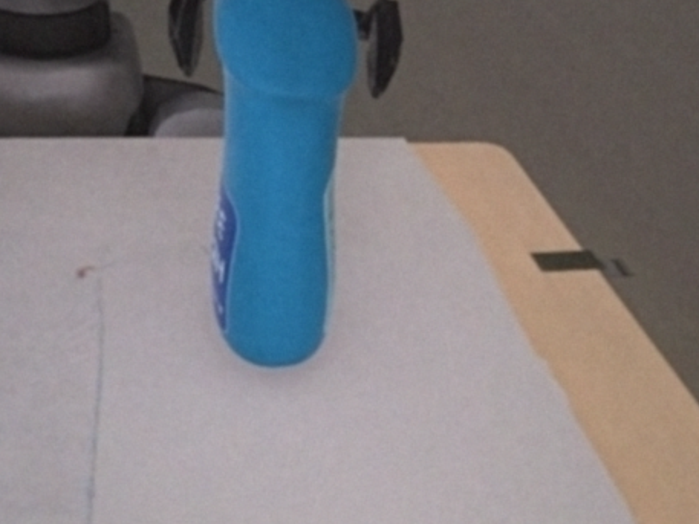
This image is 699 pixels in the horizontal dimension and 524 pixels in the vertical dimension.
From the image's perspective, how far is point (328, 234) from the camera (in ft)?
1.120

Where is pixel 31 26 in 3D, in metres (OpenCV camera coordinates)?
(-0.222, -0.164, 0.579)

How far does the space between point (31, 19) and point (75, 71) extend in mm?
43

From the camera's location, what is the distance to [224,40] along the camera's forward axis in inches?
11.84

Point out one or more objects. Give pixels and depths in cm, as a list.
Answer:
- blue detergent bottle [276,274]: 33.6 cm

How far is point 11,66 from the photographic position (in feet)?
1.921

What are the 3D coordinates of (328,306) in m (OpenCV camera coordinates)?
(-0.010, 0.020, 0.365)

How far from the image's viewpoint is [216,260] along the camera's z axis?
1.194ft

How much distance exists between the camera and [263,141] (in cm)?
30.7

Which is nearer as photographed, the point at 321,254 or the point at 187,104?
the point at 321,254

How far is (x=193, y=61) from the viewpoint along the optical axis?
15.05 inches

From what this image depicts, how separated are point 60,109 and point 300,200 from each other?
35.4 centimetres

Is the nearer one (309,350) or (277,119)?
(277,119)

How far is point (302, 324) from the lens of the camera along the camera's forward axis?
355mm

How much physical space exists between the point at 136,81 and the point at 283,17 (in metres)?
0.358

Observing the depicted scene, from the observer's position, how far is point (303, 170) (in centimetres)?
31.4

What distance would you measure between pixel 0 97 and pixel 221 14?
0.351m
